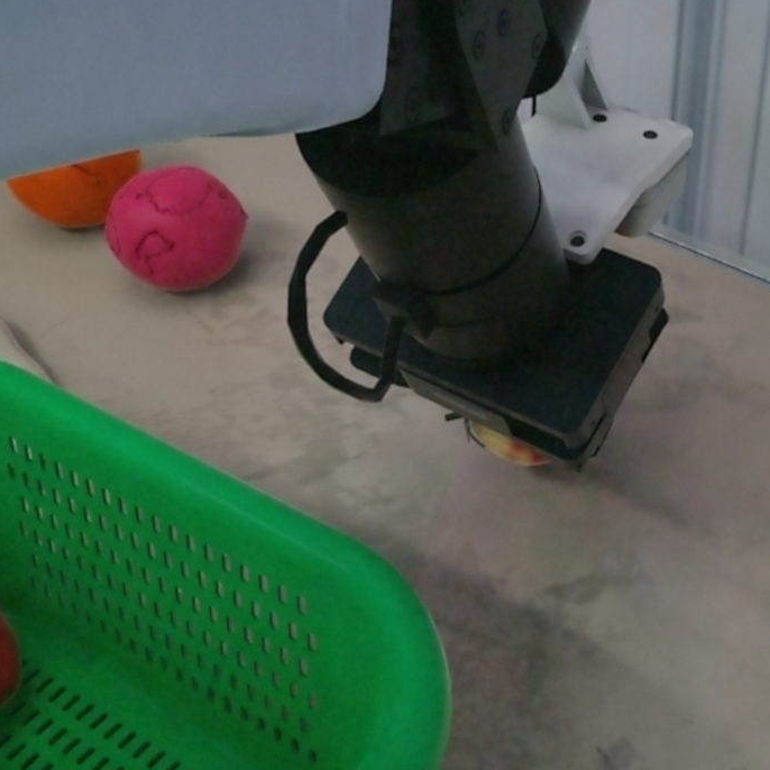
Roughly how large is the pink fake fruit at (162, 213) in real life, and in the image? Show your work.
Physical size ≈ 6.2 cm
Edges: (129, 180), (223, 274)
Size in pixels = sqrt((223 - 129)^2 + (274 - 180)^2) = 133 px
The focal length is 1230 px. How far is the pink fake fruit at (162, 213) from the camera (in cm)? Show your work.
Distance from the camera = focal length * physical size / size in pixels = 1230 * 6.2 / 133 = 57.3 cm
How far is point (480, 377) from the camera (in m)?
0.401
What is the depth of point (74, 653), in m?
0.440
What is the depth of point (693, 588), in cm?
46.5
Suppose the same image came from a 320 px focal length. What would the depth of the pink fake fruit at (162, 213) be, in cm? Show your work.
Distance from the camera = focal length * physical size / size in pixels = 320 * 6.2 / 133 = 14.9 cm
